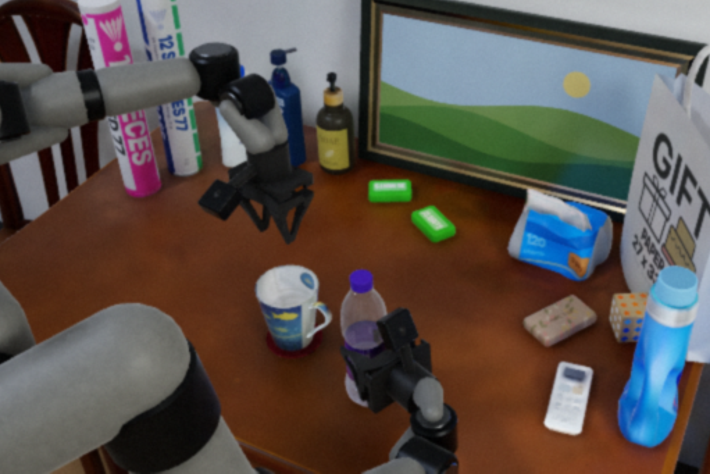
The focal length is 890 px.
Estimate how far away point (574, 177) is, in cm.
158.4
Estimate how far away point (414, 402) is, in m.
1.134
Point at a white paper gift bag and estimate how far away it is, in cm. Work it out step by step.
Position in the image: (699, 180)
Opposite edges: (694, 361), (696, 55)
Size in the image = √((696 - 694)² + (361 - 55)²) = 306 px
Real size ≈ 44.7 cm
Distance from the camera = focal length · real size / size in the image = 890 · 44.7 / 306 = 130.0 cm
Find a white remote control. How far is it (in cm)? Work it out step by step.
Position in the image: (577, 378)
Opposite edges: (551, 394), (587, 402)
Size in the image = √((587 - 551)² + (402 - 394)²) = 37 px
Real size ≈ 5.1 cm
Distance from the camera = focal length · real size / size in the image = 890 · 5.1 / 37 = 122.7 cm
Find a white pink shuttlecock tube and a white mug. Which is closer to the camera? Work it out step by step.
White pink shuttlecock tube: at (132, 132), depth ≈ 159.1 cm
White mug: at (293, 324), depth ≈ 129.8 cm
Comparison: 129.8 < 159.1
Answer: white mug
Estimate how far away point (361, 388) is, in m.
1.169
